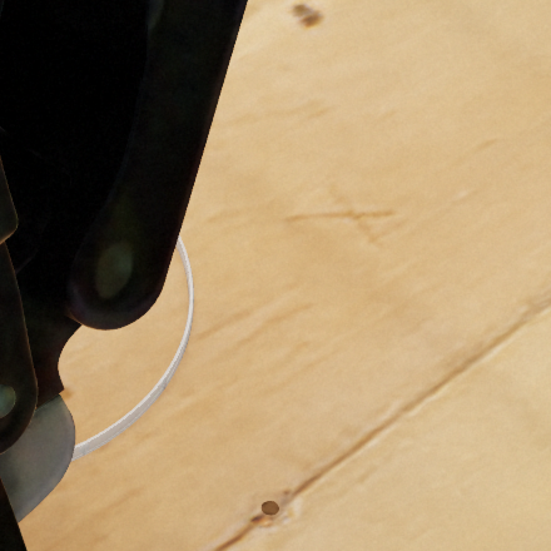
[request] Say the depth of the surface at (193,356). Report lengths in cm.
[reply] Around 53.2 centimetres
[request] Could you work out the distance between the thin circular band at (133,417) and the surface at (253,294) in cm?
[reply] Around 3.5 centimetres
[request] I need to know: is the surface at (462,55) over 79 centimetres from the camera?
[reply] No
[request] distance camera the thin circular band at (133,417)
Report lengths in cm.
[reply] Around 52.0 centimetres
[request] Where along the depth axis is the surface at (56,63), counting from the camera in cm?
[reply] Around 34.0 centimetres
